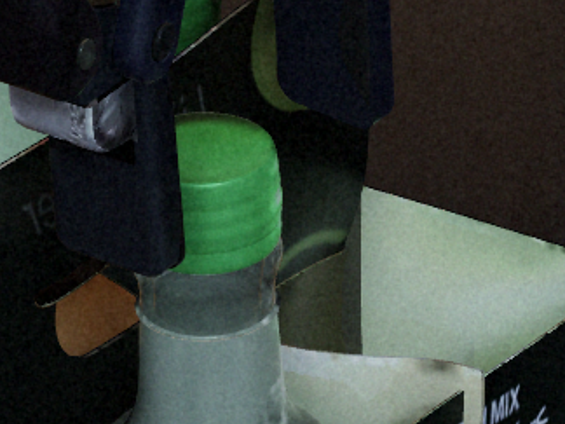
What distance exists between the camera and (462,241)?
0.730 m

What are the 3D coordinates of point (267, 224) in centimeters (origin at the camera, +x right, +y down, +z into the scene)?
(-0.2, 0.2, 63.5)

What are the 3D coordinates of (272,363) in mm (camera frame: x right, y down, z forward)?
(-2, 25, 651)

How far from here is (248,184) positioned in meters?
0.628

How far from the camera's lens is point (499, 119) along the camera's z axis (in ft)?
3.263

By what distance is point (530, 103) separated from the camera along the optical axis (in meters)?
1.002

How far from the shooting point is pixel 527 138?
986mm

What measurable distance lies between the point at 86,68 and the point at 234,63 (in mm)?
116

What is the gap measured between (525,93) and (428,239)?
0.913 feet

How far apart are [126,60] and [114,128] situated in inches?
0.53

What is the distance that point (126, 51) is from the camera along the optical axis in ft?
1.913

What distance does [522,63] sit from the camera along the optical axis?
1.021 meters

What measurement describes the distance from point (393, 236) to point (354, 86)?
0.292ft

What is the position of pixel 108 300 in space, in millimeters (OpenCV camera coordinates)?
(-32, 16, 709)

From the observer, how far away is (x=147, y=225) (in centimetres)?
60.6

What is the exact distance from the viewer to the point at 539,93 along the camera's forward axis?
1.007 m
